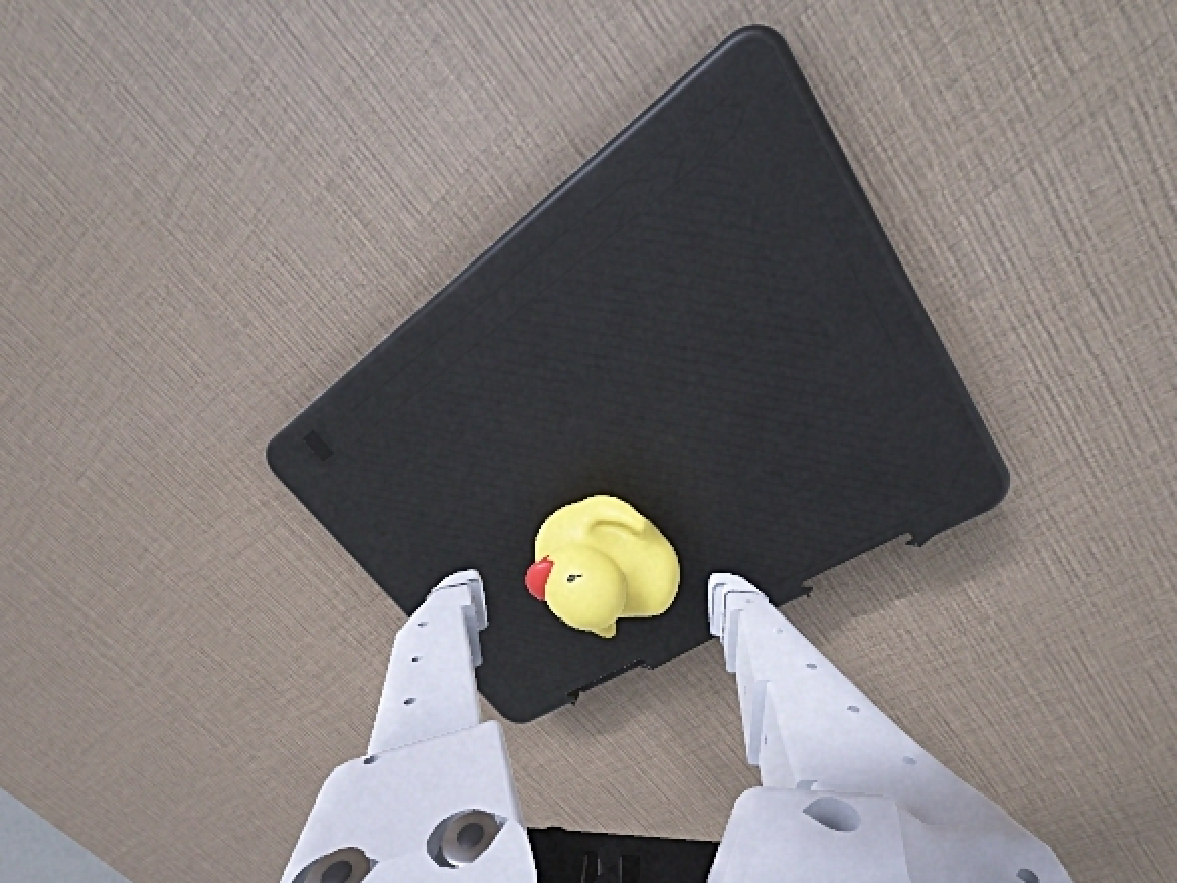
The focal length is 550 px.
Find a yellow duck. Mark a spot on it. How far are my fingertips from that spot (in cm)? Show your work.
Where the fingertips would meet: pixel (649, 584), depth ≈ 12.2 cm
Yellow duck: pixel (598, 552), depth ≈ 11.6 cm
Ahead = object depth - fingertip depth = 11.6 - 12.2 = -0.6 cm
Right of the fingertips ≈ -1.1 cm
Down from the fingertips ≈ -0.8 cm
Distance = sqrt(ahead^2 + right^2 + down^2) = sqrt((-0.6)^2 + (-1.1)^2 + (-0.8)^2) = 1.5 cm
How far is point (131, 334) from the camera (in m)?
0.157
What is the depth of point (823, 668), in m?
0.083
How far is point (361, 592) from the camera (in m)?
0.182
